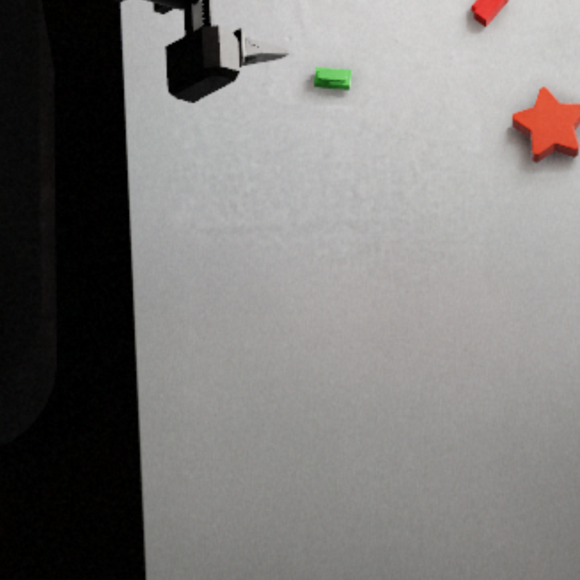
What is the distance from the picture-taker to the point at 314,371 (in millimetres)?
3358

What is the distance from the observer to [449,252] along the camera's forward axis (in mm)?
3393

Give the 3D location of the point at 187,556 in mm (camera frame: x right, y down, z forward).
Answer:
(-82, 212, 3304)

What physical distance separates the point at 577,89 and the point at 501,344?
0.775 feet

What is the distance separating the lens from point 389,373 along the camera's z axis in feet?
11.009

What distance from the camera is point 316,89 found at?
11.319 ft

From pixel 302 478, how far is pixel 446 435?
0.396 ft

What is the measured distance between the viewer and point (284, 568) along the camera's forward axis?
10.819 ft

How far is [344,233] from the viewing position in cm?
340.2

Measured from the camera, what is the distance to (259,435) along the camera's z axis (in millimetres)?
3339

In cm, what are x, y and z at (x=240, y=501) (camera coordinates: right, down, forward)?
(-4.0, 16.9, 331.9)

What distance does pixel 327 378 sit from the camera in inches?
132.11

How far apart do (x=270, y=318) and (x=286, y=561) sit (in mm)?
208

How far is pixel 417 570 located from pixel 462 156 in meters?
0.359
